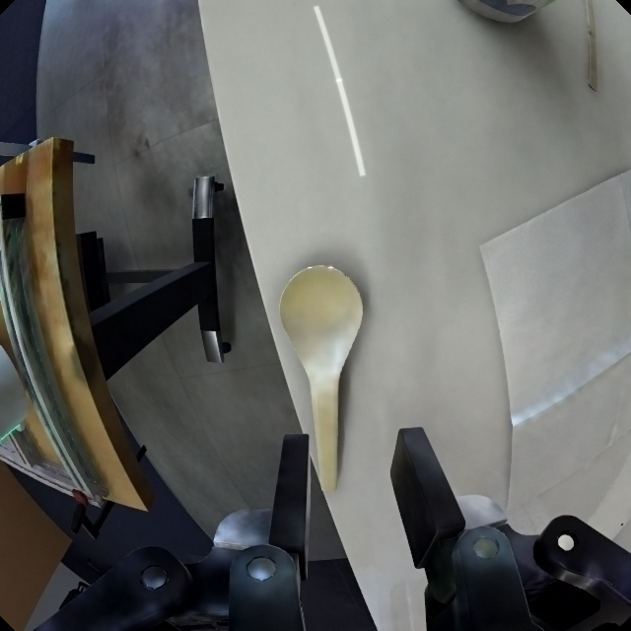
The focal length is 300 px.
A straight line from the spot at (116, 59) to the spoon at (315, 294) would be 143.2 centimetres long.
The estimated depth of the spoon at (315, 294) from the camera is 12.8 centimetres.
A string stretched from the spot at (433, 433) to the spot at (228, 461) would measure 142.4 centimetres.
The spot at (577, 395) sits 14.5 centimetres from the camera.
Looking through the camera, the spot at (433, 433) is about 15.9 centimetres away.
